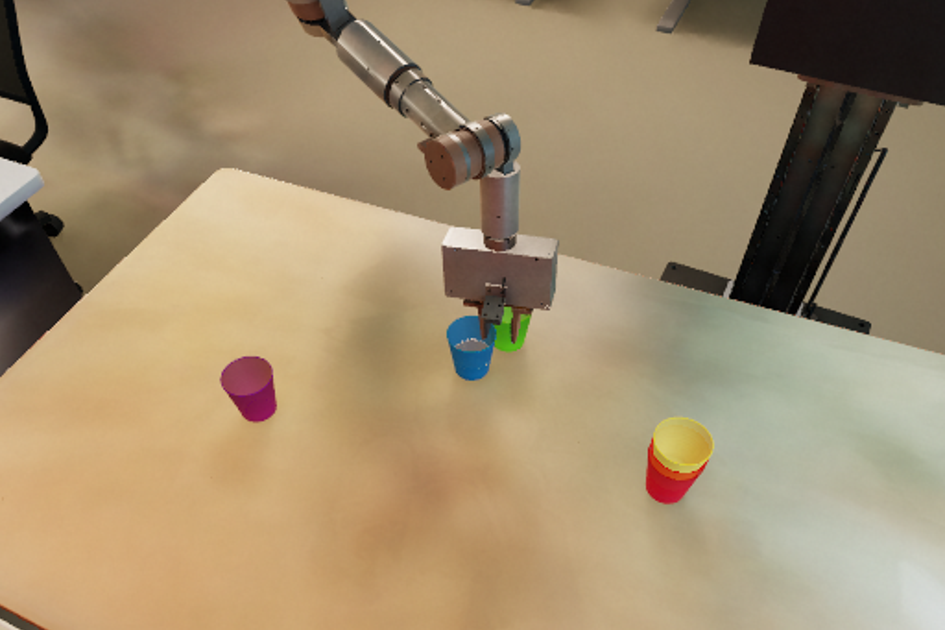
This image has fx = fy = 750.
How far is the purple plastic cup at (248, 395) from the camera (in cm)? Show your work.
Real size ≈ 9.5 cm
Edge pixels: (244, 356), (251, 421)
Size in the image = √((251 - 244)² + (421 - 356)²) = 65 px
Distance from the camera = focal length × real size / size in the image = 750 × 9.5 / 65 = 109.6 cm
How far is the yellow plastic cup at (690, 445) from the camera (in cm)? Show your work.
Real size ≈ 7.9 cm
Edge pixels: (653, 445), (713, 445)
Size in the image = 713 - 653 = 60 px
Distance from the camera = focal length × real size / size in the image = 750 × 7.9 / 60 = 98.8 cm
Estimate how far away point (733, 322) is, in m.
1.239
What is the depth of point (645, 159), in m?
2.722
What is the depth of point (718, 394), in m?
1.149
